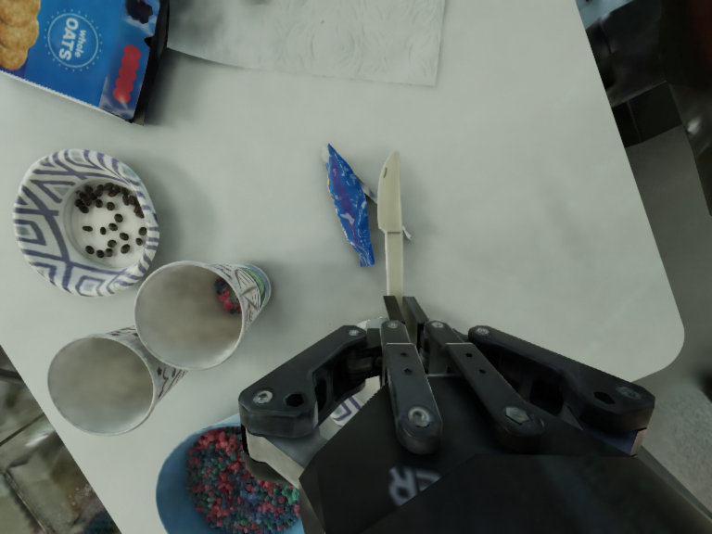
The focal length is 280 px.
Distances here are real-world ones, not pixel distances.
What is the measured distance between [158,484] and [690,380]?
1802 millimetres

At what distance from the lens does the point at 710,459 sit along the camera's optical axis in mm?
1194

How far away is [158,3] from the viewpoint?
263 millimetres

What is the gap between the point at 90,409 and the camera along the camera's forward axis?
0.805ft

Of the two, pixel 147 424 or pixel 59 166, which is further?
pixel 147 424

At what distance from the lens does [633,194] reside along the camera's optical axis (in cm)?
31.8

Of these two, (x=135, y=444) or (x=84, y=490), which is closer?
(x=135, y=444)

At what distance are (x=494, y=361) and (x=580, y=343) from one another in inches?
11.91

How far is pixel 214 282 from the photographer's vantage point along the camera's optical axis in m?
0.316

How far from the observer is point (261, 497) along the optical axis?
0.323 meters

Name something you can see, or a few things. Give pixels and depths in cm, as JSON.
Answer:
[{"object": "patterned paper bowl", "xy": [38, 225], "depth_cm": 30.1}, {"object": "cream knife", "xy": [388, 198], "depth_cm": 19.3}, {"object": "paper cup", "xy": [198, 333], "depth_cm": 27.0}]

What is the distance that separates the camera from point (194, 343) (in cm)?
25.5

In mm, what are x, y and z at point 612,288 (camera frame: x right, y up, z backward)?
(303, -26, -332)

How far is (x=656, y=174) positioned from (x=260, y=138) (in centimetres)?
143.1

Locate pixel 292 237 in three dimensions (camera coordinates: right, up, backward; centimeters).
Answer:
(-7.4, 3.4, -32.6)

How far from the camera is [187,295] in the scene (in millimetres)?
275

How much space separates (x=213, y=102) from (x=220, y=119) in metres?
0.018

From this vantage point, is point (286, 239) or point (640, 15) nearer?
point (286, 239)
